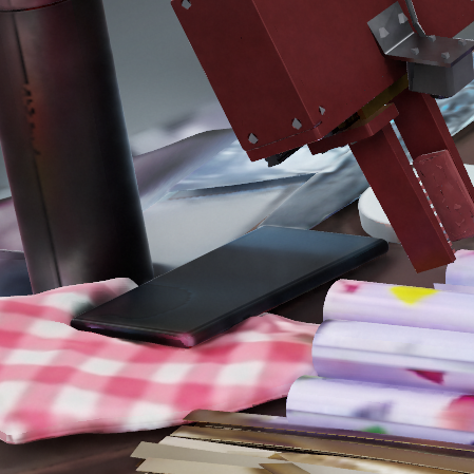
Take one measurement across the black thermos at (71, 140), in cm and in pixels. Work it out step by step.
True span ~ 6.4 cm
Edges: (3, 154), (126, 129)
Span in pixels = sqrt((126 - 3)**2 + (154 - 129)**2) = 126 px
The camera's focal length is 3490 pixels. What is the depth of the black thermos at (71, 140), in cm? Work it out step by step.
Distance = focal length * true span / span in pixels = 3490 * 6.4 / 126 = 177.3 cm
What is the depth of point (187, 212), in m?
1.904
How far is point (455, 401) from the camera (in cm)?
157.3
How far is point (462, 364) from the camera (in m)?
1.571
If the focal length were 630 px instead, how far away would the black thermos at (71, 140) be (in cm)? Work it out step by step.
Distance = focal length * true span / span in pixels = 630 * 6.4 / 126 = 32.0 cm
